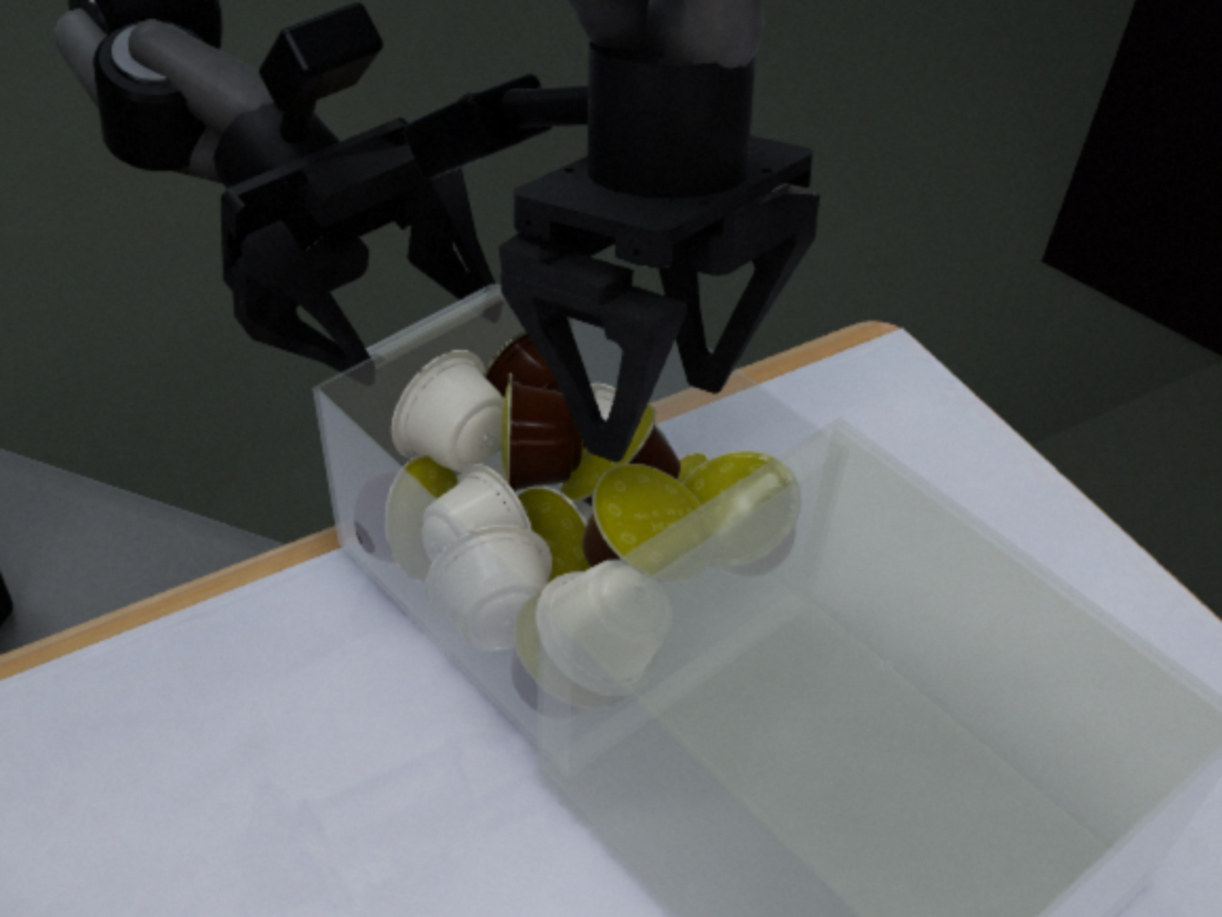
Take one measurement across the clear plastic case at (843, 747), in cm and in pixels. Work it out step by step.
Actual span ≈ 18.8 cm
Opposite edges: (668, 916), (1037, 561)
Span in the image = sqrt((1037 - 668)^2 + (916 - 561)^2) = 512 px
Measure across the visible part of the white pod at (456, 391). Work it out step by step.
Actual span ≈ 5.3 cm
Opposite edges: (438, 463), (467, 350)
Span in the image = sqrt((467 - 438)^2 + (463 - 350)^2) = 117 px
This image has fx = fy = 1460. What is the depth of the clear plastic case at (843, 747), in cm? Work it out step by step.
Distance = focal length * actual span / span in the image = 1460 * 18.8 / 512 = 53.6 cm
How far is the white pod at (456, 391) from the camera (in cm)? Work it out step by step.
Distance = focal length * actual span / span in the image = 1460 * 5.3 / 117 = 66.1 cm
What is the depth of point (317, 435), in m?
1.580
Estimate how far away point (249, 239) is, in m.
0.639
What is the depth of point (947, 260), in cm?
177.2
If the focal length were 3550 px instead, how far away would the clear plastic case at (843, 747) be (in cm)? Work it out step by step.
Distance = focal length * actual span / span in the image = 3550 * 18.8 / 512 = 130.4 cm
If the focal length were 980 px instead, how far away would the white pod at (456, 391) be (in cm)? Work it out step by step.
Distance = focal length * actual span / span in the image = 980 * 5.3 / 117 = 44.4 cm
